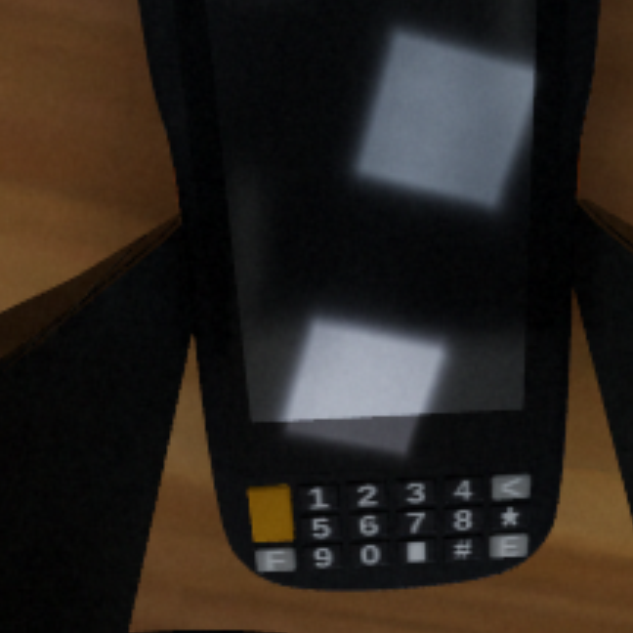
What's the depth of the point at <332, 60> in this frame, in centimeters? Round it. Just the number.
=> 12
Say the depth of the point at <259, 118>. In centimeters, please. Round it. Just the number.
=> 12
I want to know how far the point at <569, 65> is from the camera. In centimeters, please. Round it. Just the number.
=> 11
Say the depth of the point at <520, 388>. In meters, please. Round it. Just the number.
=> 0.15
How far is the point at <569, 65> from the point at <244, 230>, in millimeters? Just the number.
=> 62
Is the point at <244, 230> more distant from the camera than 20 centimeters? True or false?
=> False
